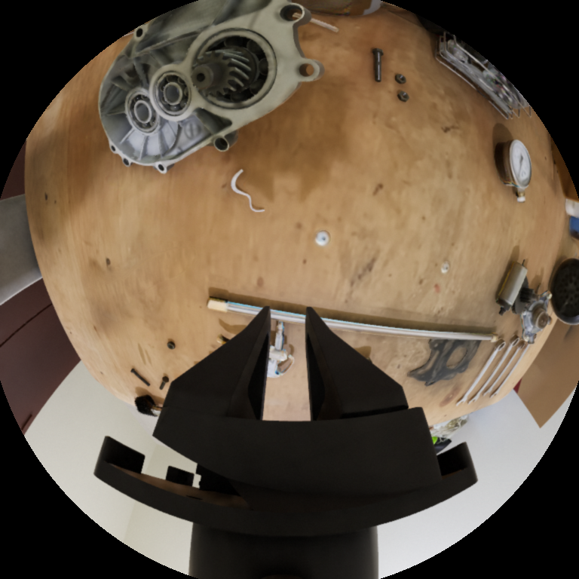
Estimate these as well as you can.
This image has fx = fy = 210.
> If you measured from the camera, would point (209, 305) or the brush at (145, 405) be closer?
Point (209, 305).
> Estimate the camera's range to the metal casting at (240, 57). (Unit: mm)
47 millimeters.
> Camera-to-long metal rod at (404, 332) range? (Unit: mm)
205 millimeters.
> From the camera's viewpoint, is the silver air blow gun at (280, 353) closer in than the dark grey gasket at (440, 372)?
Yes.
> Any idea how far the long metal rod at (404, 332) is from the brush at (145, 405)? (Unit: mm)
423 millimeters.
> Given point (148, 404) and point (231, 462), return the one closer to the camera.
Point (231, 462).
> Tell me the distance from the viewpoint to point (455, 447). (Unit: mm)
31 millimeters.
